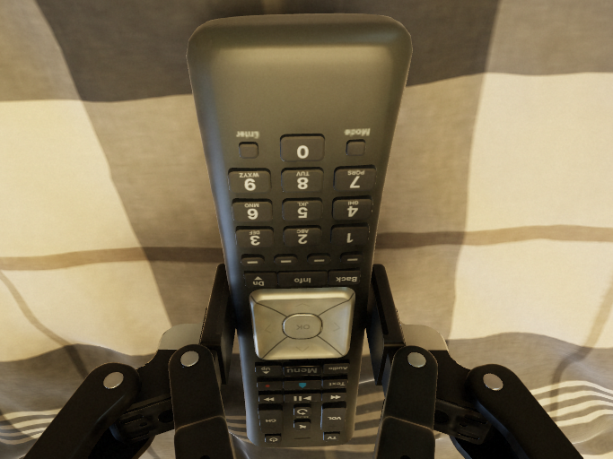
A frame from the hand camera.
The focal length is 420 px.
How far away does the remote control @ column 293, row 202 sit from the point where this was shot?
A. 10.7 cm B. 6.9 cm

A

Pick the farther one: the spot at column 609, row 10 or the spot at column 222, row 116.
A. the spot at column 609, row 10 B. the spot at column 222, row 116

A

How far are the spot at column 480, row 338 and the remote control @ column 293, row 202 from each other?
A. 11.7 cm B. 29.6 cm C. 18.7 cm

C

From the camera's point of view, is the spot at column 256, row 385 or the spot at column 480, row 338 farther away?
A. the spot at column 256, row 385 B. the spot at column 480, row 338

B

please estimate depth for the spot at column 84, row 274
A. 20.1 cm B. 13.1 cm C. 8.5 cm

A

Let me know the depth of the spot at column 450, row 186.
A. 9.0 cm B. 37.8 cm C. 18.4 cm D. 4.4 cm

C

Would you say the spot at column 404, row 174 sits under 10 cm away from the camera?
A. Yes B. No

B

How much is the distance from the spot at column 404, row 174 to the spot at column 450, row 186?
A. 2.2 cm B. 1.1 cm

A

